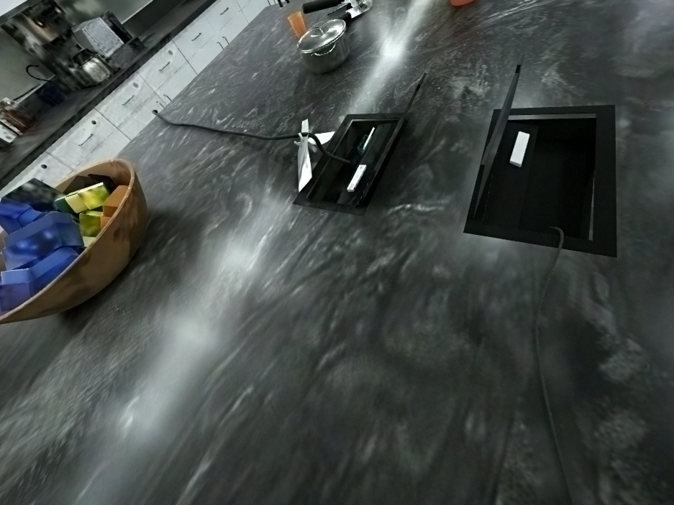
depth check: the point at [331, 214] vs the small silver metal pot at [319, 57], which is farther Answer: The small silver metal pot at [319, 57]
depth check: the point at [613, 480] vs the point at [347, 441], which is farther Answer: The point at [347, 441]
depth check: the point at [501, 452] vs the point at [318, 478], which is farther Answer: The point at [318, 478]
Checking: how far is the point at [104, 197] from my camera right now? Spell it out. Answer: Five hundred ten millimetres
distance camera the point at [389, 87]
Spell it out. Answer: Five hundred forty millimetres
